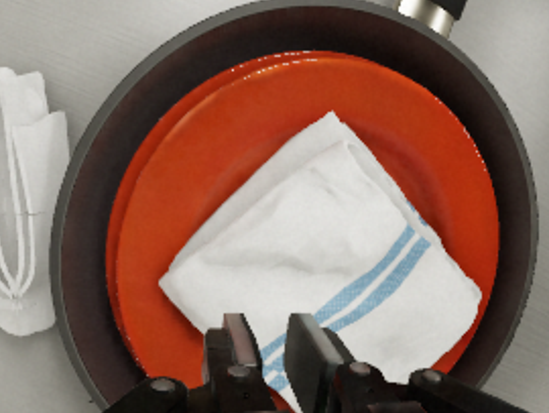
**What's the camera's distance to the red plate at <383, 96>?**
Seen from the camera, the red plate at <383, 96> lies at a depth of 306 mm.

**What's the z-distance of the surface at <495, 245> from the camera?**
The camera is separated from the surface at <495, 245> by 340 mm.

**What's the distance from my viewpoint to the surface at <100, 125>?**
The distance between the lens and the surface at <100, 125> is 252 mm.

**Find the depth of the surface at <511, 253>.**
From where the picture was taken, the surface at <511, 253> is about 341 mm away.

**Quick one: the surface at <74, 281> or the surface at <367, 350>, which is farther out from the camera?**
Out of the surface at <367, 350> and the surface at <74, 281>, the one further from the camera is the surface at <367, 350>.

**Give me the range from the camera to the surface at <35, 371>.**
The surface at <35, 371> lies at roughly 323 mm from the camera.

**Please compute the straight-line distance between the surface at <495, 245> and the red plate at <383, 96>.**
The distance separating the surface at <495, 245> and the red plate at <383, 96> is roughly 131 mm.

